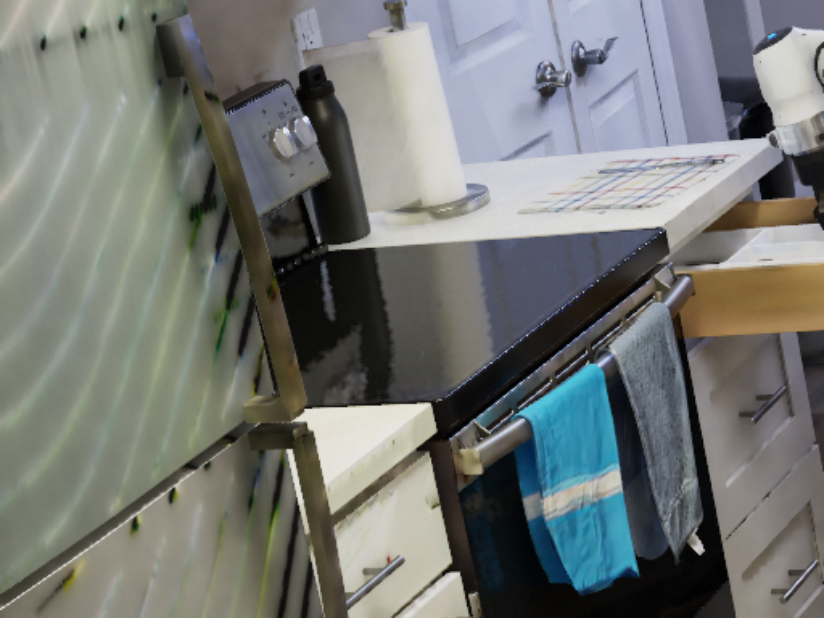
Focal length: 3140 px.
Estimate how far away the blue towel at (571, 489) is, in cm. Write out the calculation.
True size: about 27.5 cm
Endpoints: (555, 387), (589, 593)
Size in pixels = sqrt((589 - 555)^2 + (593 - 387)^2) = 209 px
Distance from the camera = focal length * true size / size in pixels = 3140 * 27.5 / 209 = 413.2 cm
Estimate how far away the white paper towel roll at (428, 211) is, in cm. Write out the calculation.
True size: about 16.2 cm
Endpoints: (391, 224), (488, 191)
Size in pixels = sqrt((488 - 391)^2 + (224 - 191)^2) = 102 px
Distance from the camera = focal length * true size / size in pixels = 3140 * 16.2 / 102 = 498.7 cm
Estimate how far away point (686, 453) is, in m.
4.399
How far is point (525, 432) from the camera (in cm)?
403.2
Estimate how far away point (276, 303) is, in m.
3.173
